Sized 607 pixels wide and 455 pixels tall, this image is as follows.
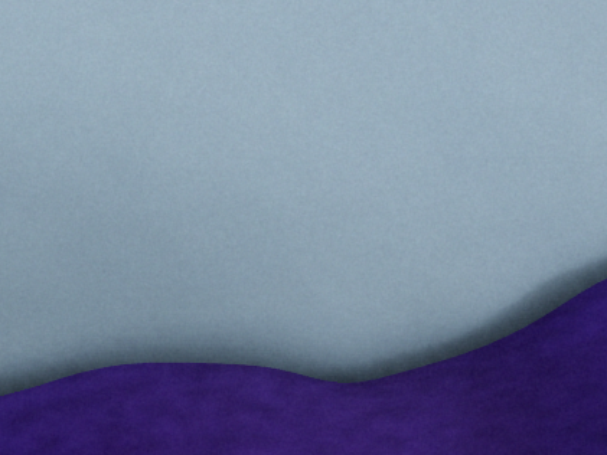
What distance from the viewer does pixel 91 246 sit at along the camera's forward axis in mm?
216

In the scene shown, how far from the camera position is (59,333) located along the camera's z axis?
8.37 inches

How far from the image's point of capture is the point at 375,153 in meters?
0.22

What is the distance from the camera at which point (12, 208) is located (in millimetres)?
218

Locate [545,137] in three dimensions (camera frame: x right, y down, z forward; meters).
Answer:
(0.031, -0.012, 0.222)

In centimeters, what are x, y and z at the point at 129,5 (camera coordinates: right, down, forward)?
(-2.3, -2.9, 22.7)

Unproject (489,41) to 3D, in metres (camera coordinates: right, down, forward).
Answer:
(0.024, -0.024, 0.226)

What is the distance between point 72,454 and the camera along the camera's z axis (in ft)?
0.63

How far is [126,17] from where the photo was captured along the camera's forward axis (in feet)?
0.74

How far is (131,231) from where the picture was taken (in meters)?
0.22

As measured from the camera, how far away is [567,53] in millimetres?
226

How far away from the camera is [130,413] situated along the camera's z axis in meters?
0.20
